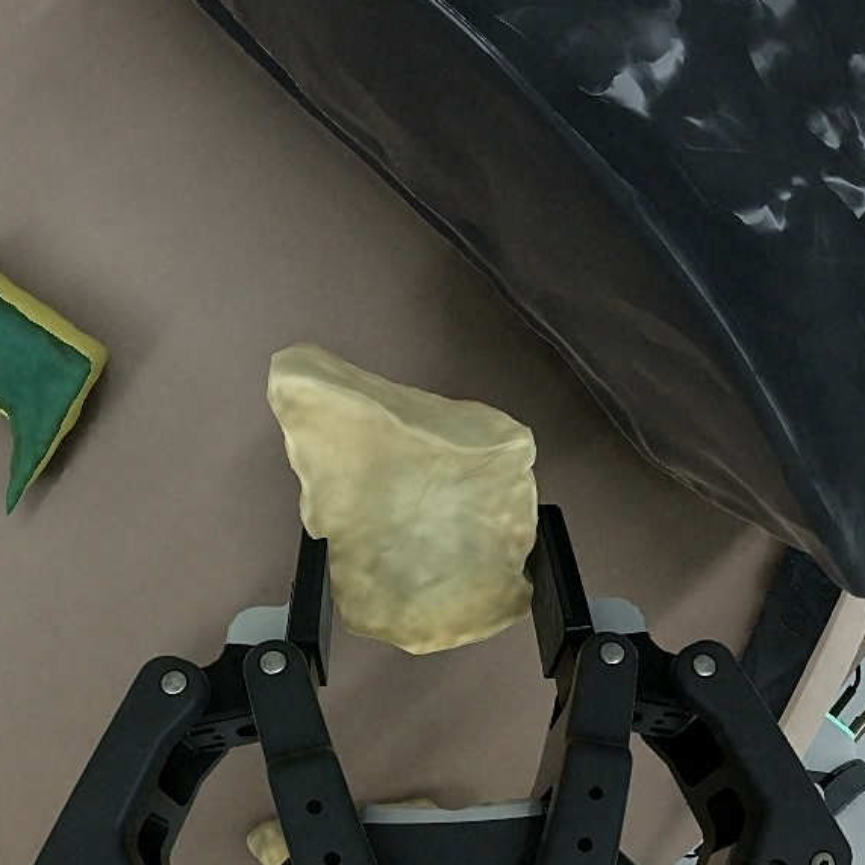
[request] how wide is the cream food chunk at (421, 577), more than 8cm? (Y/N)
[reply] N.
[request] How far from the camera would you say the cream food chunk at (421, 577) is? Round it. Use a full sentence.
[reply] In camera coordinates, the cream food chunk at (421, 577) has a depth of 13cm.
